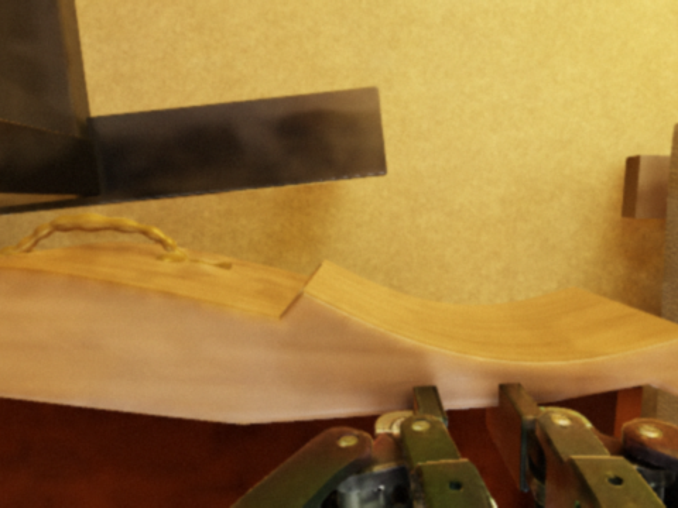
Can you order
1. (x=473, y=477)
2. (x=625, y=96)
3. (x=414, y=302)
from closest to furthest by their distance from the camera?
(x=473, y=477) < (x=414, y=302) < (x=625, y=96)

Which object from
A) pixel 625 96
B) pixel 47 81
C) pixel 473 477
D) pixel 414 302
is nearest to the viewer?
pixel 473 477

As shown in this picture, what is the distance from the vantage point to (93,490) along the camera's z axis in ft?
0.789

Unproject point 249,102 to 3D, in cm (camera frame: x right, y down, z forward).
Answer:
(-7.9, -13.4, 42.8)

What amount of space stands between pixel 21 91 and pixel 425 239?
418mm

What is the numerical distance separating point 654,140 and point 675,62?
89 mm

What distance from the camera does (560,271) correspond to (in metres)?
0.563

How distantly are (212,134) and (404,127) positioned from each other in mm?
228

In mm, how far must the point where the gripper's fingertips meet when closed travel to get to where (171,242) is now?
128

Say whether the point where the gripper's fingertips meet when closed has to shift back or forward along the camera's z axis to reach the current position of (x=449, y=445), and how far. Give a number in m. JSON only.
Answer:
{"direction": "back", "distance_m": 0.054}

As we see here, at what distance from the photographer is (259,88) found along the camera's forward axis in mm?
559

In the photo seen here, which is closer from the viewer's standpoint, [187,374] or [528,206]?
[187,374]

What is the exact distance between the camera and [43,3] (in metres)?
0.414

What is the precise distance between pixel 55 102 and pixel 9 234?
25.3cm

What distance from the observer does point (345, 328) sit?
0.144 meters

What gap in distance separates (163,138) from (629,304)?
54.5 centimetres

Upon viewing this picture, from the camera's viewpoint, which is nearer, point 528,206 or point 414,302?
point 414,302

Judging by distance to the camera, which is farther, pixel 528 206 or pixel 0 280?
pixel 528 206

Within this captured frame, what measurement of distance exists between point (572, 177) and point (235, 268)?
478mm

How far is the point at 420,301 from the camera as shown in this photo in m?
0.220

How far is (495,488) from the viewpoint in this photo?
23.0cm

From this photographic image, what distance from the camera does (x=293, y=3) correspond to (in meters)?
0.548

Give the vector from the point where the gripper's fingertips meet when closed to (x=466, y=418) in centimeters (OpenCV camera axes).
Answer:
(2.1, 3.1, 6.6)

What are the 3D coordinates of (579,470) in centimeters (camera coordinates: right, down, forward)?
(4.5, 4.1, 8.9)

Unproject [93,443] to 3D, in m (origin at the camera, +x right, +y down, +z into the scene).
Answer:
(-0.118, 0.092, 0.238)

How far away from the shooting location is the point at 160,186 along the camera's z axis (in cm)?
44.0

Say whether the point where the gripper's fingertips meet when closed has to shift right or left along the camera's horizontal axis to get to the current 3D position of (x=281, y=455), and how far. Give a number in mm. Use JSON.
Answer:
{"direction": "left", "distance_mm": 68}
